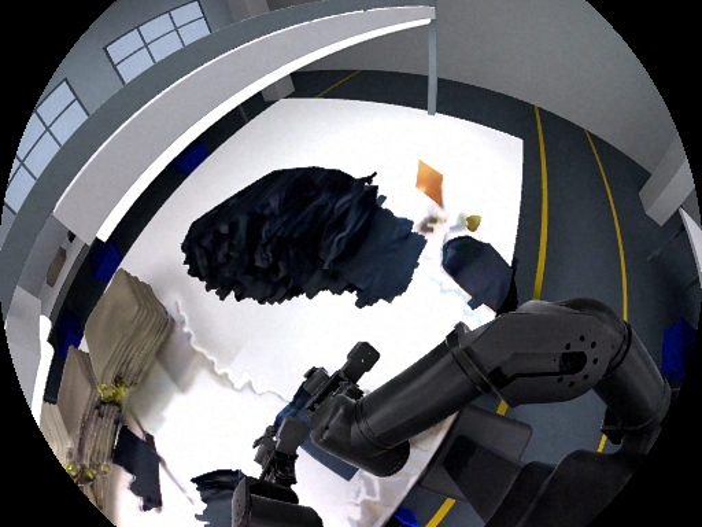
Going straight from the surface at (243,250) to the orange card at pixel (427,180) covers 759 mm.
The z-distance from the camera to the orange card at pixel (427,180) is 919 mm.
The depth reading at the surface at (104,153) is 125 mm.
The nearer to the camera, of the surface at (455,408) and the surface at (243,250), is the surface at (455,408).
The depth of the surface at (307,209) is 854 mm.
